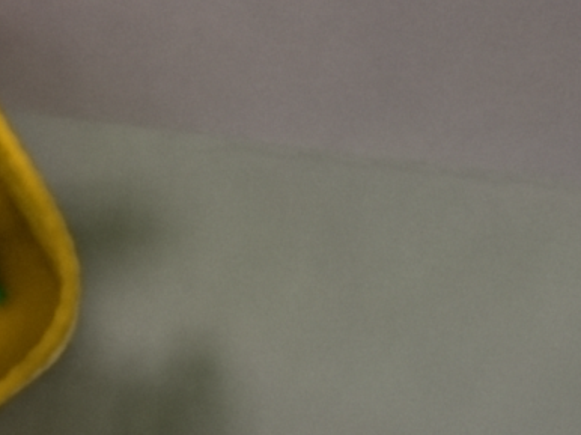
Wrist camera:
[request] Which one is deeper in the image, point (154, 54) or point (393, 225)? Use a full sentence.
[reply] Between point (393, 225) and point (154, 54), the object deeper in the scene is point (393, 225).
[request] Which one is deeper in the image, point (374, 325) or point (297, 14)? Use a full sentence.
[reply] Between point (297, 14) and point (374, 325), the object deeper in the scene is point (374, 325).
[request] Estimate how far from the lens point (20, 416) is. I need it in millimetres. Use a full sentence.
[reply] The z-distance from the camera to point (20, 416) is 248 millimeters.
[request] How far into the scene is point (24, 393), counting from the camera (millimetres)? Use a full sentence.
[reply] The z-distance from the camera to point (24, 393) is 252 millimeters.
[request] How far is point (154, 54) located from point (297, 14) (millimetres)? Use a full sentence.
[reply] A string stretched from point (154, 54) to point (297, 14) would measure 68 millimeters.
